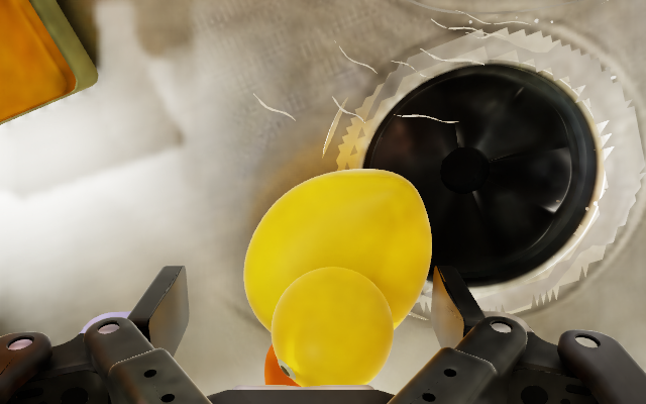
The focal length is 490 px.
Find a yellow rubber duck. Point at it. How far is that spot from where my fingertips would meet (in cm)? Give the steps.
Where the fingertips would meet: at (309, 275), depth ≈ 17.9 cm
Yellow rubber duck: at (344, 279), depth ≈ 13.8 cm
Forward = object depth - fingertip depth = 13.8 - 17.9 = -4.1 cm
Right of the fingertips ≈ 1.1 cm
Down from the fingertips ≈ -0.5 cm
Straight-line distance = √(forward² + right² + down²) = √((-4.1)² + 1.1² + (-0.5)²) = 4.3 cm
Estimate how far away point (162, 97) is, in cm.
17.1
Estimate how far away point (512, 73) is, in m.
0.176
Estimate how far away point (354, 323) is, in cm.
12.9
